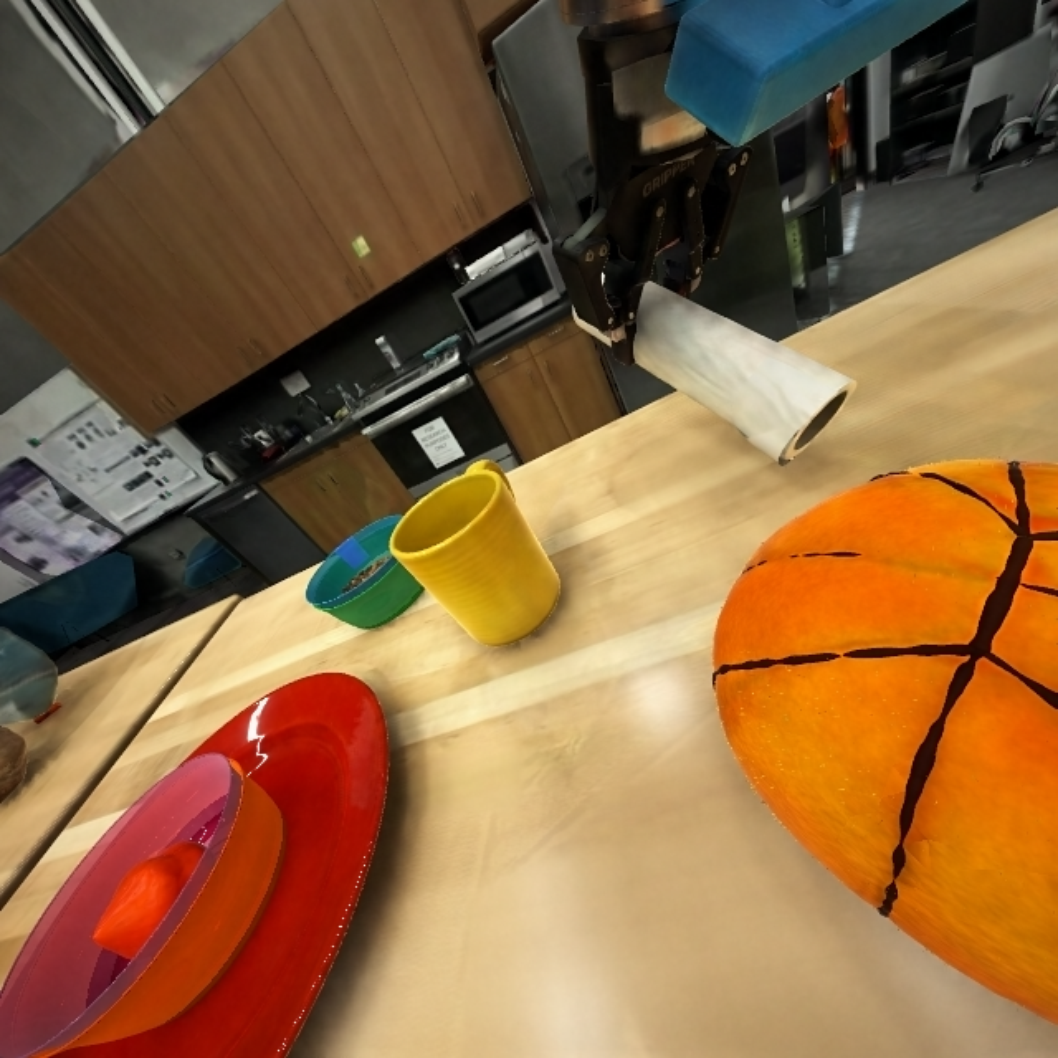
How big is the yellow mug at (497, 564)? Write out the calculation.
Physical size ≈ 12.6 cm
Edge pixels: (430, 494), (548, 617)
Apparent size = √((548 − 430)² + (617 − 494)²) = 170 px
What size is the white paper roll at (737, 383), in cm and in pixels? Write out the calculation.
Physical size ≈ 13.9 cm
Edge pixels: (635, 334), (826, 427)
Apparent size = √((826 − 635)² + (427 − 334)²) = 212 px
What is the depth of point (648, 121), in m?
0.189
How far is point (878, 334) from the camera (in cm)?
36.5
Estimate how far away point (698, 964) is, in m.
0.138
